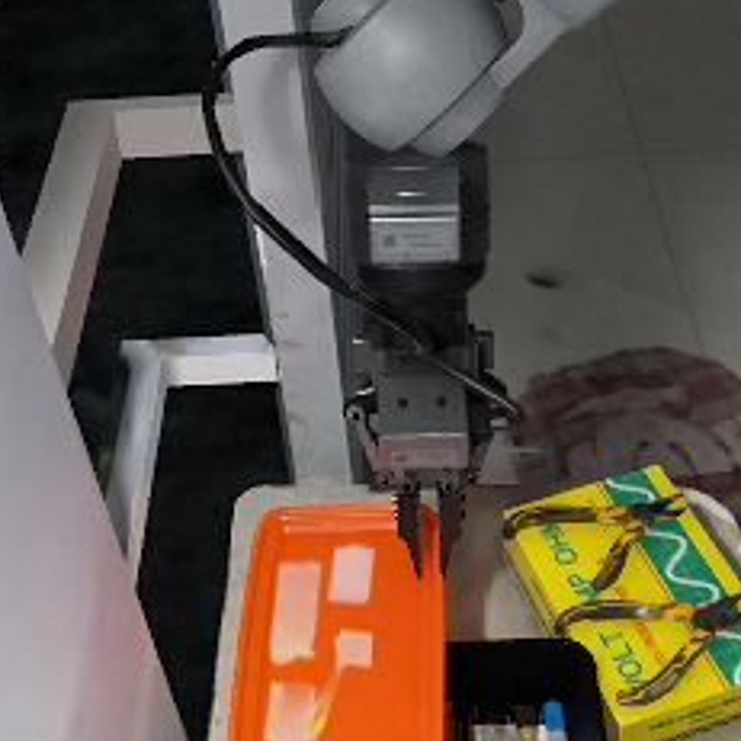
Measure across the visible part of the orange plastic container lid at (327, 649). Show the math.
Actual size ≈ 12.0 cm
Edges: (237, 649), (445, 649)
Size in pixels = 445 − 237 = 208 px
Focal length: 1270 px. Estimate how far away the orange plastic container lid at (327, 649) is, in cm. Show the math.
Depth = focal length × actual size / size in pixels = 1270 × 12.0 / 208 = 73.3 cm
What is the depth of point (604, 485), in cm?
88.4
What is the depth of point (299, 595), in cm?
76.2
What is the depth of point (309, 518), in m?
0.80
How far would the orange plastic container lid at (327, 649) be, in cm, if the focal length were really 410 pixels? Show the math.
Depth = focal length × actual size / size in pixels = 410 × 12.0 / 208 = 23.7 cm
